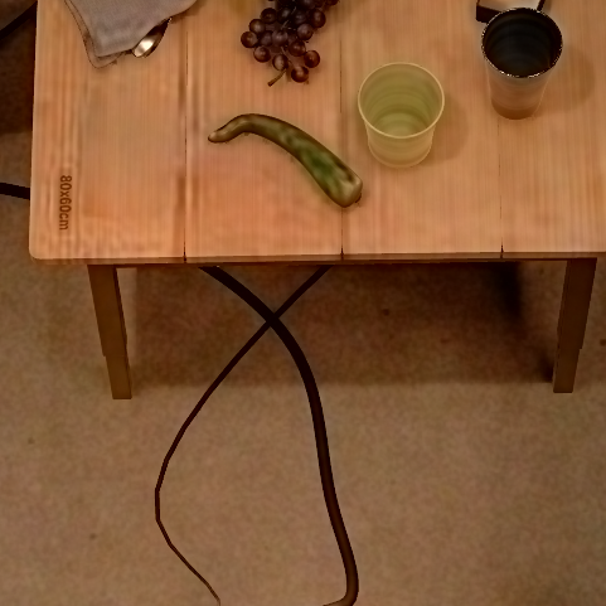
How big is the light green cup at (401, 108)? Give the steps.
Real size ≈ 10.4 cm
Opposite edges: (401, 61), (401, 168)
Size in pixels = 168 − 61 = 107 px
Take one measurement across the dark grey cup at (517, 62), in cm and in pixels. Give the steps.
Real size ≈ 7.0 cm
Opposite edges: (481, 47), (550, 76)
Size in pixels = √((550 − 481)² + (76 − 47)²) = 75 px
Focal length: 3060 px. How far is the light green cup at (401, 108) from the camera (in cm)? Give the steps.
Distance = focal length × real size / size in pixels = 3060 × 10.4 / 107 = 297.4 cm
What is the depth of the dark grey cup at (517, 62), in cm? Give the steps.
Distance = focal length × real size / size in pixels = 3060 × 7.0 / 75 = 285.6 cm
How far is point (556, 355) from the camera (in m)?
3.21
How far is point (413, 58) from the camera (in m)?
2.93
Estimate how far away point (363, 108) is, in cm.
283.8
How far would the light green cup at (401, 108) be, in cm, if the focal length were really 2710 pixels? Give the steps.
Distance = focal length × real size / size in pixels = 2710 × 10.4 / 107 = 263.4 cm
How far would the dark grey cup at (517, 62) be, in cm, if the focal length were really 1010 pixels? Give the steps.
Distance = focal length × real size / size in pixels = 1010 × 7.0 / 75 = 94.3 cm
